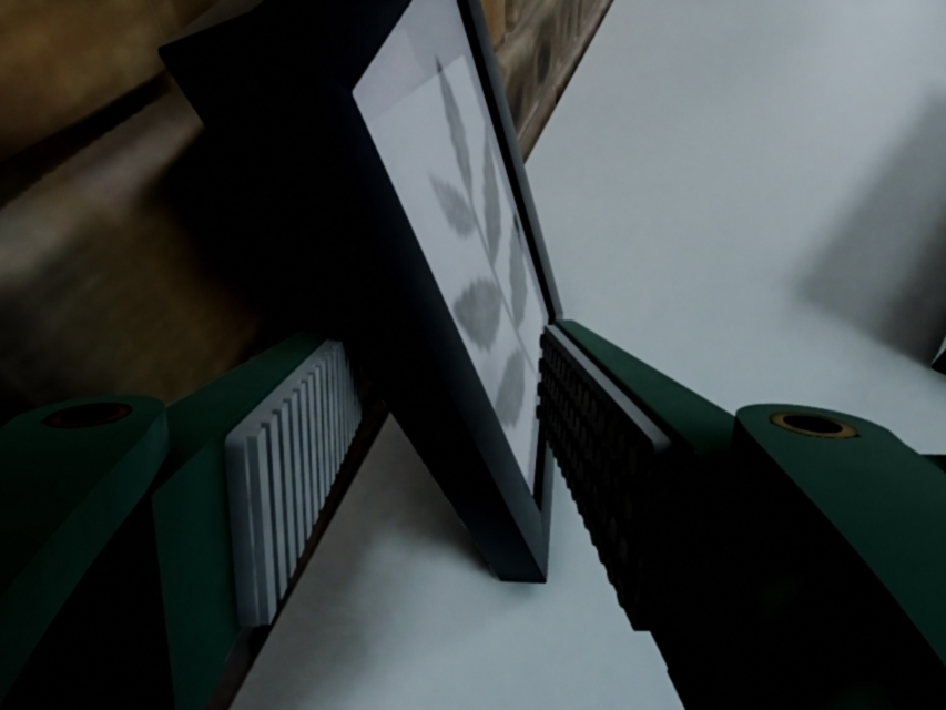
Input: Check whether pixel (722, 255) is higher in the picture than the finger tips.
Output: Yes.
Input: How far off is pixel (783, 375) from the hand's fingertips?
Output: 15.7 cm.
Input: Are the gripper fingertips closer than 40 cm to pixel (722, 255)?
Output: Yes.
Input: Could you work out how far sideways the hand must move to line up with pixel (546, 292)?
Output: 3.6 cm to the right.
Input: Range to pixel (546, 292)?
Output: 21.1 cm.
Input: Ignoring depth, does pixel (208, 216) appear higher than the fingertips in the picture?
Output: Yes.
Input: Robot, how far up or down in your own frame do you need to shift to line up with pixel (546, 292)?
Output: 0.6 cm up.
